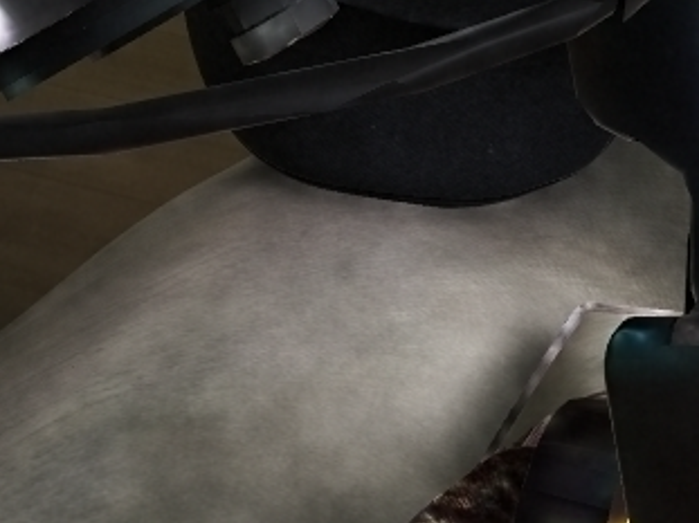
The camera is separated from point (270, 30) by 273 millimetres.
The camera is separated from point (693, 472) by 240 millimetres.
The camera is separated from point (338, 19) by 635 millimetres.
